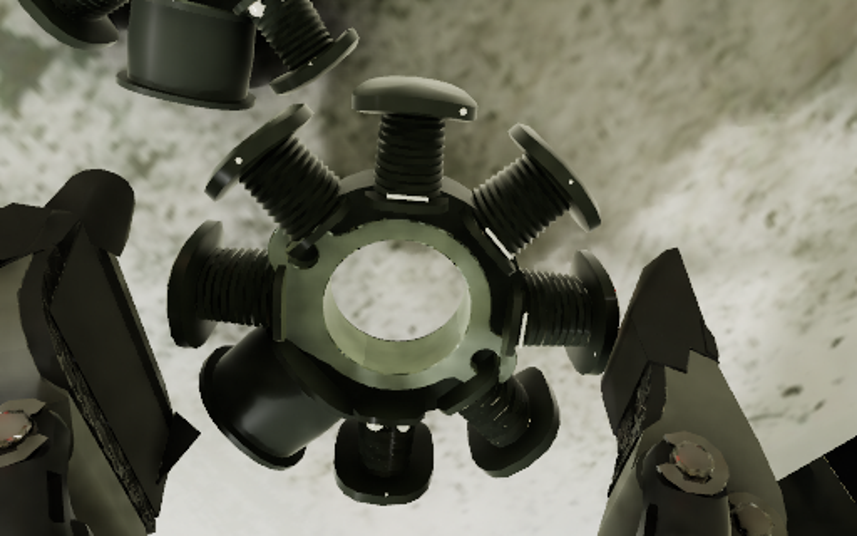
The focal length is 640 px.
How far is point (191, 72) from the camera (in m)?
0.14
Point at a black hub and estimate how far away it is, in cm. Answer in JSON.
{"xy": [196, 44], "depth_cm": 13.3}
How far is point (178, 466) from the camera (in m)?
0.21
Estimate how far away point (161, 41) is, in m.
0.13
